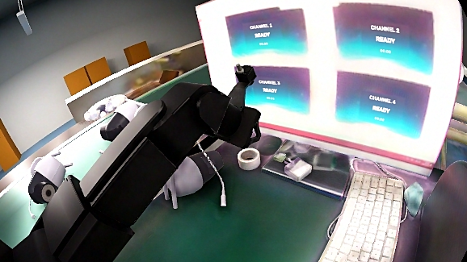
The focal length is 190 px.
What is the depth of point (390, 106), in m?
0.215
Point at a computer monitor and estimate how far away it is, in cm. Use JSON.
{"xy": [356, 81], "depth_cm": 24.5}
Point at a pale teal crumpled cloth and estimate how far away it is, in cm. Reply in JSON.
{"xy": [412, 197], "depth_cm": 21.8}
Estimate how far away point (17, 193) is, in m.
0.429
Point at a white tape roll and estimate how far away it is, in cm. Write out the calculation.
Location: (251, 165)
Edges: (237, 159), (260, 159)
Size in the image = 260 - 237 = 23 px
Real size ≈ 5.5 cm
Distance from the camera = focal length * real size / size in the image = 190 * 5.5 / 23 = 45.4 cm
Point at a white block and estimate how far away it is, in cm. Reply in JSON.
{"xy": [298, 165], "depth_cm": 39.7}
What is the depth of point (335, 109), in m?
0.295
